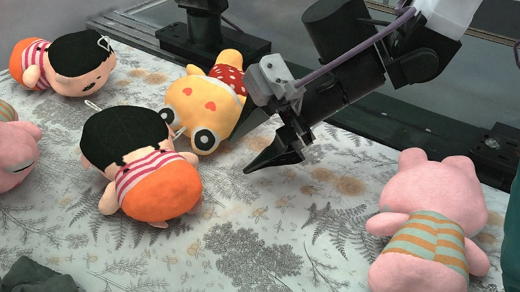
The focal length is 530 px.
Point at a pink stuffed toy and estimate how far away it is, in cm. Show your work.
Pixel: (419, 218)
Edges: (369, 219), (487, 219)
Apparent size = 487 - 369 = 118 px
True size ≈ 12.9 cm
Depth = focal length × true size / apparent size = 530 × 12.9 / 118 = 57.9 cm
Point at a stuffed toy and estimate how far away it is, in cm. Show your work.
Pixel: (74, 73)
Edges: (10, 73), (115, 58)
Apparent size = √((115 - 10)² + (73 - 58)²) = 106 px
True size ≈ 16.9 cm
Depth = focal length × true size / apparent size = 530 × 16.9 / 106 = 84.5 cm
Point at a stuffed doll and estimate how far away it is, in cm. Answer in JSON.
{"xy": [172, 192], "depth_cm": 59.8}
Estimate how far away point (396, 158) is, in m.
0.752
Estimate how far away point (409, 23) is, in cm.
58.6
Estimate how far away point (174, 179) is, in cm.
60.0
